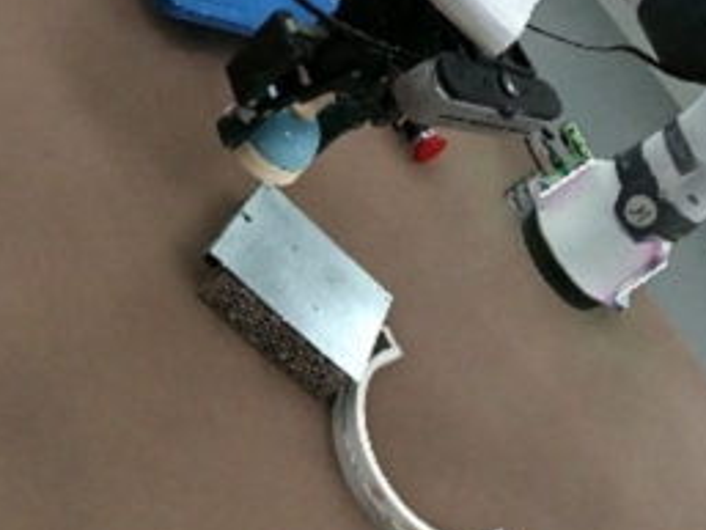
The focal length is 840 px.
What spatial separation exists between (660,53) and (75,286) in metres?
0.36

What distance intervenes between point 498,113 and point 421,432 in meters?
0.29

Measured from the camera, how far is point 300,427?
54.9 cm

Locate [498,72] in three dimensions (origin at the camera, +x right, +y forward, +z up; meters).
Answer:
(0.075, 0.427, 0.100)

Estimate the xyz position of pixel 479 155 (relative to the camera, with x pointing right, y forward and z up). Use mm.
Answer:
(148, 975, 128)

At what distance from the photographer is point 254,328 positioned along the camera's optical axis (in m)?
0.55

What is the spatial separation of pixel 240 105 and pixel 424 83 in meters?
0.13

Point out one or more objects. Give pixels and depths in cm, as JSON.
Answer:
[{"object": "silver metal box", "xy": [289, 254], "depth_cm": 57.3}]

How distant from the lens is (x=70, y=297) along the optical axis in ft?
1.56

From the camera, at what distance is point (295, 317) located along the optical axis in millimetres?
543

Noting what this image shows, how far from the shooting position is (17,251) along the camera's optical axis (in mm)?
463

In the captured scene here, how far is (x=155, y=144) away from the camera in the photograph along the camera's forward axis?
0.59m

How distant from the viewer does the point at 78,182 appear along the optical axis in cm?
52.3

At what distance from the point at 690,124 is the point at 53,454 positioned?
68.9cm

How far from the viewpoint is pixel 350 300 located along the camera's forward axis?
0.59m
